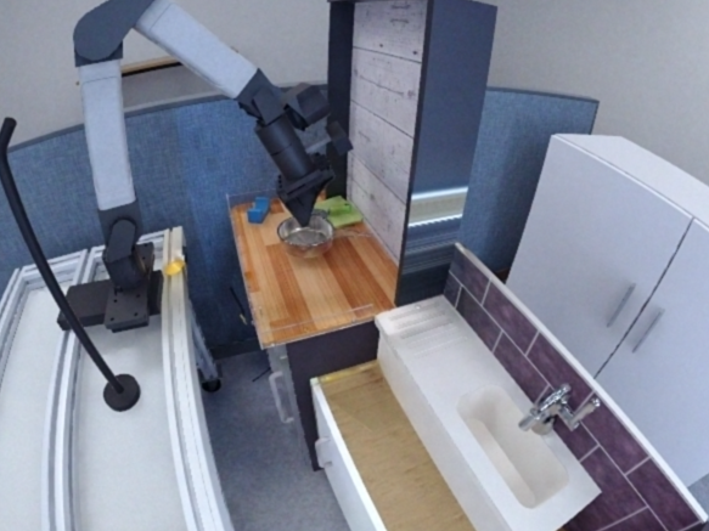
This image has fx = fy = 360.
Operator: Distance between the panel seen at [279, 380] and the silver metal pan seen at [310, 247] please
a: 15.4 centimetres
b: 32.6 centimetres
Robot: b
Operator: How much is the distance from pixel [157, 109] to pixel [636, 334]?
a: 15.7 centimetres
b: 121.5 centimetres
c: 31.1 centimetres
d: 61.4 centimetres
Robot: b
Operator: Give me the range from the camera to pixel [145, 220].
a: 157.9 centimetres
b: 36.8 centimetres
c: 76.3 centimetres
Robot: c
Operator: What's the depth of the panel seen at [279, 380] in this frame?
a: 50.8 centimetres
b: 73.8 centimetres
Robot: b
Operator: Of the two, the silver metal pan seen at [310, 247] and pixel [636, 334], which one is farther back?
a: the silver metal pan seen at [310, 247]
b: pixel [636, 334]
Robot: b
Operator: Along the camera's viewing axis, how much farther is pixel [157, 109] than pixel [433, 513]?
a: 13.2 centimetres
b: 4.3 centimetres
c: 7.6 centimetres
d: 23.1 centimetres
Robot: d
